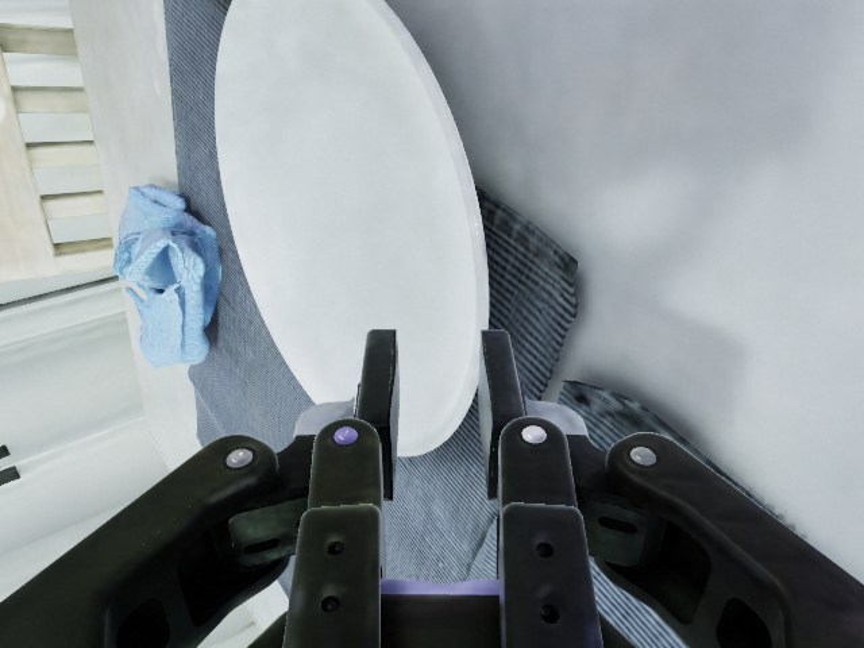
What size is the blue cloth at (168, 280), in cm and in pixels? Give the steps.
True span ≈ 12.3 cm
Edge pixels: (158, 186), (177, 362)
Apparent span = √((177 − 158)² + (362 − 186)²) = 177 px
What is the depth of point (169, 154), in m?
0.480
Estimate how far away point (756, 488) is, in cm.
17.7
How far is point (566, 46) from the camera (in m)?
0.183
